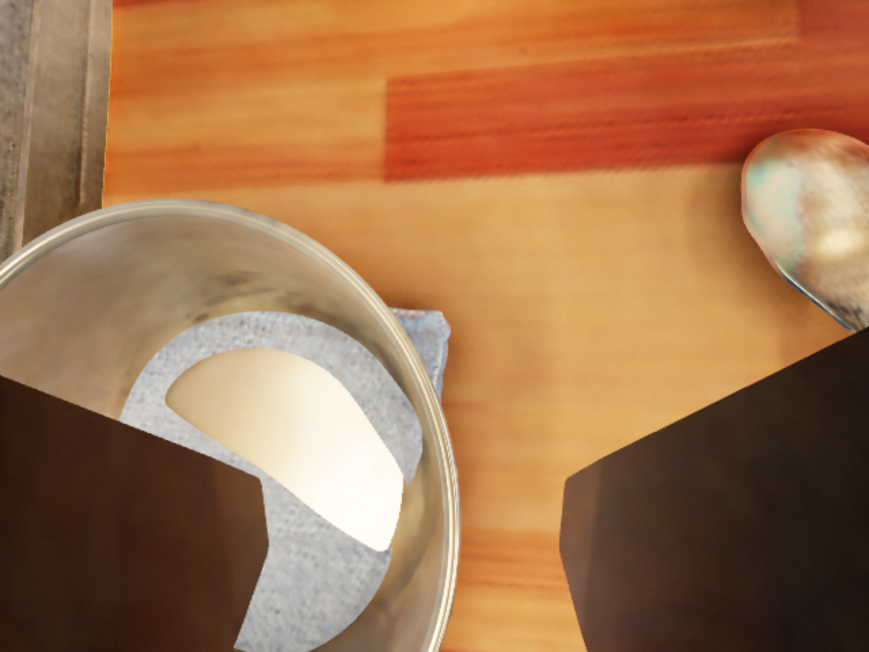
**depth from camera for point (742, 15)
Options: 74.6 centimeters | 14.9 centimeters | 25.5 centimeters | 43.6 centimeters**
14.9 centimeters

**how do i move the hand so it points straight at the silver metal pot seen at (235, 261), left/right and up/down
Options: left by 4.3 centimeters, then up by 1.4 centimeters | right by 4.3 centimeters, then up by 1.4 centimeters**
left by 4.3 centimeters, then up by 1.4 centimeters

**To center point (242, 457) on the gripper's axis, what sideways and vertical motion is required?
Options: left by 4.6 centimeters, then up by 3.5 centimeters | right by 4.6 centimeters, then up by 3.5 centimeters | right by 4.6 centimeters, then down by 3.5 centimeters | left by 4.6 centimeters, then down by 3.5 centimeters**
left by 4.6 centimeters, then down by 3.5 centimeters

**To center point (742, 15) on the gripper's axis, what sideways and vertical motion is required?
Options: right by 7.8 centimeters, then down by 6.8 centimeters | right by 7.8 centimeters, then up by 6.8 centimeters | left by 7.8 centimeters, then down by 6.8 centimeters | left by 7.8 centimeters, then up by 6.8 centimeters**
right by 7.8 centimeters, then up by 6.8 centimeters

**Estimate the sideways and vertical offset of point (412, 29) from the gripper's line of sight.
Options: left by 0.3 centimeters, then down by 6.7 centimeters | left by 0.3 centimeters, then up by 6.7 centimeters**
left by 0.3 centimeters, then up by 6.7 centimeters

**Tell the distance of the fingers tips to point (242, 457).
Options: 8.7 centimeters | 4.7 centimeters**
8.7 centimeters

